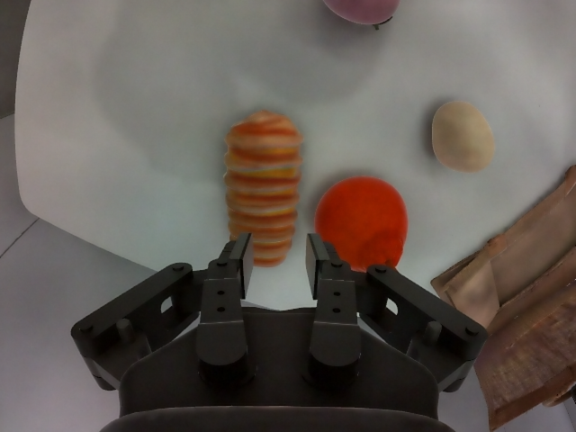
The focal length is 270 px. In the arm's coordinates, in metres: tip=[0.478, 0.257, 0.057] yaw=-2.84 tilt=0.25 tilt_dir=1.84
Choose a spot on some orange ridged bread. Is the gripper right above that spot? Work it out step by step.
Orange ridged bread: pixel (259, 201)
Where the gripper would land: (281, 195)
Offset right in the picture ≈ -0.016 m
Offset up in the picture ≈ -0.002 m
Picture right, in the arm's axes = (cos(yaw), sin(yaw)) = (cos(-2.84), sin(-2.84)) = (-0.955, -0.297)
Picture up, in the arm's axes = (-sin(yaw), cos(yaw)) = (0.297, -0.955)
Move = offset right × picture right + offset up × picture up = -0.016 × (-0.955, -0.297) + (-0.002) × (0.297, -0.955) = (0.015, 0.007) m
Goal = tip + move = (0.478, 0.257) + (0.015, 0.007) = (0.493, 0.264) m
Length of the move = √(0.015² + 0.007²) = 0.017 m
Lined up (within 0.02 m)? 0.017 < 0.02, so yes
